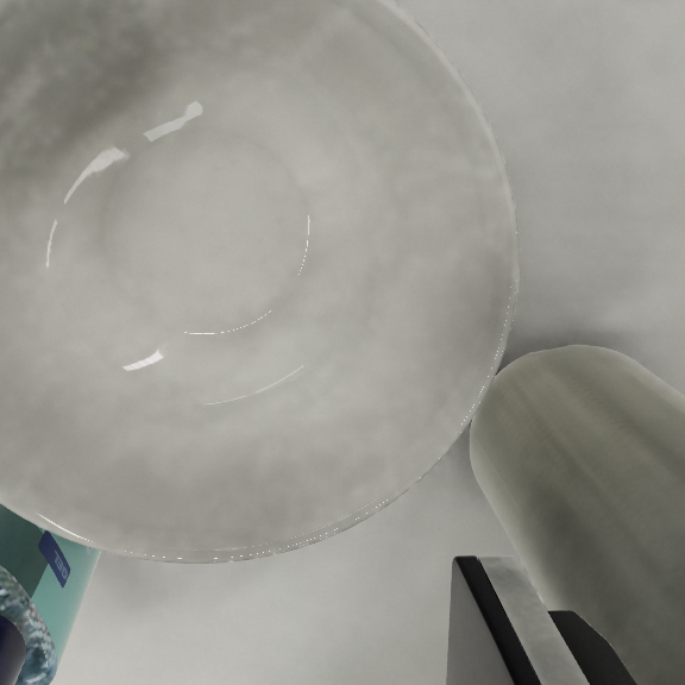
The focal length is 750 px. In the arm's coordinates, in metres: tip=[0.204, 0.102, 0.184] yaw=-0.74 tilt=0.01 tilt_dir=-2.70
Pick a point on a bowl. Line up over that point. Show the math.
Bowl: pixel (282, 293)
Where the gripper would land: (240, 297)
Offset right in the image ≈ 0.014 m
Offset up in the image ≈ 0.002 m
Image right, in the arm's axes = (cos(yaw), sin(yaw)) = (cos(-0.74), sin(-0.74)) = (0.738, -0.674)
Image up, in the arm's axes = (-sin(yaw), cos(yaw)) = (0.674, 0.738)
Move = offset right · image right + offset up · image up = 0.014 · (0.738, -0.674) + 0.002 · (0.674, 0.738) = (0.012, -0.008) m
New position = tip + move = (0.204, 0.102) + (0.012, -0.008) = (0.216, 0.094) m
Length of the move = √(0.012² + (-0.008)²) = 0.014 m
Lined up to begin with (within 0.02 m)? 0.014 < 0.02, so yes
